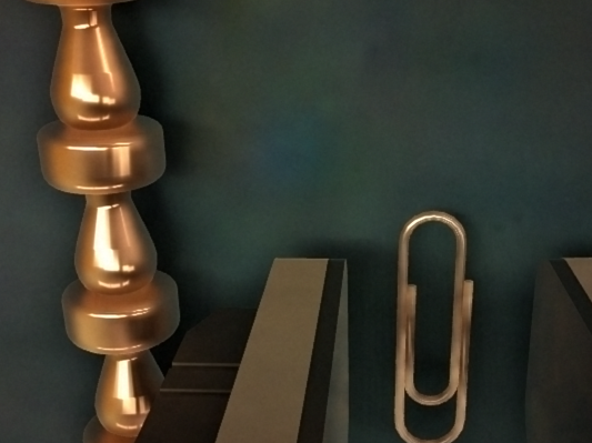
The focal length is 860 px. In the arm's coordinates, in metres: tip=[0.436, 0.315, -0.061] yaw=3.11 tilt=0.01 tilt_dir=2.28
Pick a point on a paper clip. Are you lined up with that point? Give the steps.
Paper clip: pixel (408, 336)
Going straight down, the gripper lands at: (435, 318)
Offset right in the image: about -0.003 m
Offset up in the image: about 0.000 m
Image right, in the arm's axes = (cos(yaw), sin(yaw)) = (cos(3.11), sin(3.11)) = (-1.000, 0.032)
Image up, in the arm's axes = (-sin(yaw), cos(yaw)) = (-0.032, -1.000)
Move = offset right * image right + offset up * image up = -0.003 * (-1.000, 0.032) + 0.000 * (-0.032, -1.000) = (0.003, 0.000) m
New position = tip + move = (0.436, 0.315) + (0.003, 0.000) = (0.439, 0.315) m
Distance to move = sqrt(0.003^2 + 0.000^2) = 0.003 m
Lined up (within 0.02 m)? 0.003 < 0.02, so yes
